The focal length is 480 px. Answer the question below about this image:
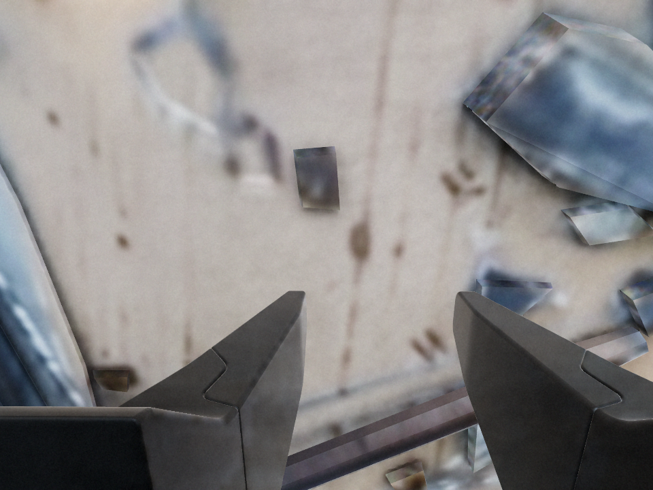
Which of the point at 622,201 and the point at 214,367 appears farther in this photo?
the point at 622,201

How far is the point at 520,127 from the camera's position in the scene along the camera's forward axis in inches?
6.14

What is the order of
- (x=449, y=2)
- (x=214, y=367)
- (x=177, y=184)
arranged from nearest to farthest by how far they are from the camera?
1. (x=214, y=367)
2. (x=449, y=2)
3. (x=177, y=184)

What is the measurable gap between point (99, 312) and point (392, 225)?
0.125m

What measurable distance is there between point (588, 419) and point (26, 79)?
0.633 feet

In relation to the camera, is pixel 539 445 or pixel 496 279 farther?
pixel 496 279

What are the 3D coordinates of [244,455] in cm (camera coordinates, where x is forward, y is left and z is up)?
(6.3, 1.1, -2.8)

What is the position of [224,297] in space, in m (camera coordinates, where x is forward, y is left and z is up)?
(0.195, 0.042, -0.021)

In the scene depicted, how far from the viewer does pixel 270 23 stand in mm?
161

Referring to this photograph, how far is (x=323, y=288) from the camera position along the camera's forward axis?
0.194m

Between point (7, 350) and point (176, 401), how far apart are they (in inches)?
6.54

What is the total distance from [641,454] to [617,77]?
0.459 feet

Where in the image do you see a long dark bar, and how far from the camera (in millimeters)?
(392, 438), 190 millimeters

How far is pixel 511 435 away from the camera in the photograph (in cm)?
8.0

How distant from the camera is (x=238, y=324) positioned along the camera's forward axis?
0.199 meters

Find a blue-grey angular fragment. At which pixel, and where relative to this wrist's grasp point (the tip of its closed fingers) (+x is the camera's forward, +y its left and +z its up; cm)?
[558, 86], offset (4.0, -6.2, 6.7)

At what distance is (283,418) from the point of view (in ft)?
0.278

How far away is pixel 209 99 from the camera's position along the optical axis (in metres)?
0.170

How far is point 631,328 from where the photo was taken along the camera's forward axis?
0.627ft
